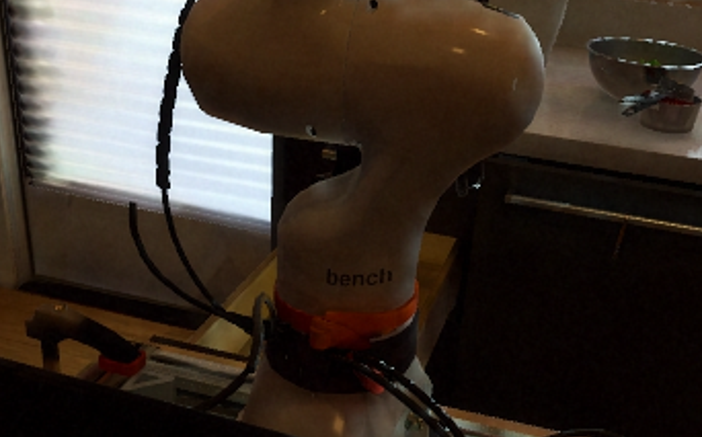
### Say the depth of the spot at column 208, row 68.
Approx. 0.564m.

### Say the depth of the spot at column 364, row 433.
Approx. 0.611m.

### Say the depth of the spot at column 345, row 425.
Approx. 0.609m.

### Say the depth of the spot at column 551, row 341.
Approx. 1.243m.

